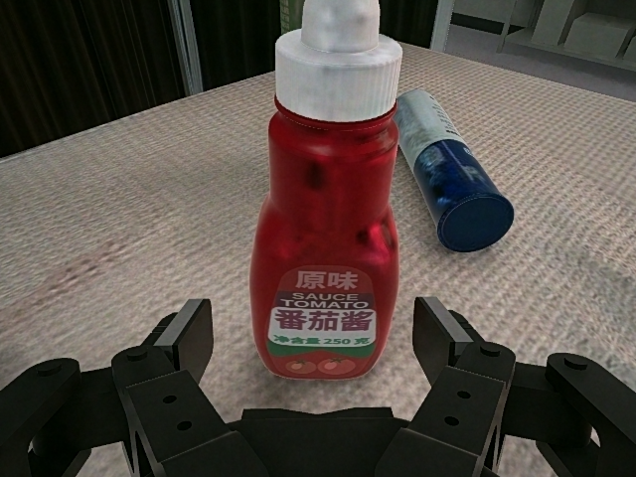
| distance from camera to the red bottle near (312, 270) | 6 inches |
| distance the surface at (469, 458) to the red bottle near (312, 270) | 4 inches |
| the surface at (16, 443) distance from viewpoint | 3 inches |
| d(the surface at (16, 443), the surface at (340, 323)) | 4 inches |
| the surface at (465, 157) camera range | 11 inches |
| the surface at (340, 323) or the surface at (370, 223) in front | the surface at (370, 223) |
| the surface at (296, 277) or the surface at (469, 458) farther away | the surface at (296, 277) |
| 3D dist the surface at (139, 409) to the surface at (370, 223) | 4 inches |
